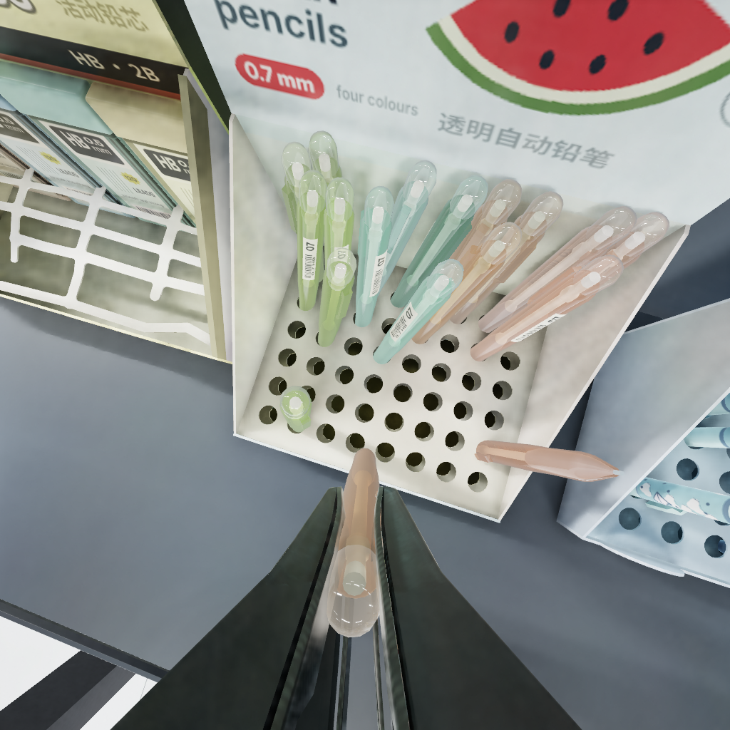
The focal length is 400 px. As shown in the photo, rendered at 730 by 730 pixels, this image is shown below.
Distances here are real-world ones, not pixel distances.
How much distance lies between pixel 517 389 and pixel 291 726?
0.694 feet

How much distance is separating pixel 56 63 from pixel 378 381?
21.4 centimetres

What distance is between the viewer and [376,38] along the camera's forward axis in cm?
10.1

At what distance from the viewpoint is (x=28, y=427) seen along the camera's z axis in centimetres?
28.0

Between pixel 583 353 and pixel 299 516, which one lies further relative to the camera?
pixel 299 516

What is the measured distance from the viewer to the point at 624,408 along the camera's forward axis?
0.213 m

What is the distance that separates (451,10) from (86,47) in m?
0.142

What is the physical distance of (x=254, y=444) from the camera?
10.55 inches

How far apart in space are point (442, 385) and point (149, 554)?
0.220m

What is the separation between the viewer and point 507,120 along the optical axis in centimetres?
11.2

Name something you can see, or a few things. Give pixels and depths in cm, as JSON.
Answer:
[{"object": "mechanical pencil", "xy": [437, 252], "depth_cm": 16.7}, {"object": "turquoise pencil", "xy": [374, 261], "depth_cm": 16.4}, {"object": "translucent pencil", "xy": [558, 291], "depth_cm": 14.4}, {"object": "green pencil", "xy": [311, 245], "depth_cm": 16.8}]

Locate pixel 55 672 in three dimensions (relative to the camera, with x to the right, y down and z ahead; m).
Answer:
(-0.291, 0.289, 0.380)

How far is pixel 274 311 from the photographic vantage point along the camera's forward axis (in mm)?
235

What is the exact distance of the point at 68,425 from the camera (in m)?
0.278

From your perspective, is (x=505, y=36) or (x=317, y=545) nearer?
(x=317, y=545)

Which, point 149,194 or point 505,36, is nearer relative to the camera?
point 505,36

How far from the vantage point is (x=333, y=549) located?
0.068 m

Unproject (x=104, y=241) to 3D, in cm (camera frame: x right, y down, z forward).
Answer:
(-18.5, -8.8, 28.8)
